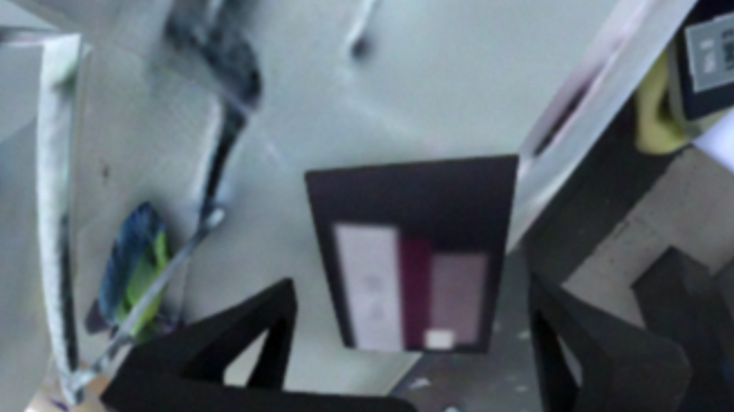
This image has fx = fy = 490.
Set the gripper width for the dark card at (424, 256): how wide is it? In metres, please.
=> 0.068 m
How far does the camera sit from the dark card at (424, 256)? In metres, please.
=> 0.176 m
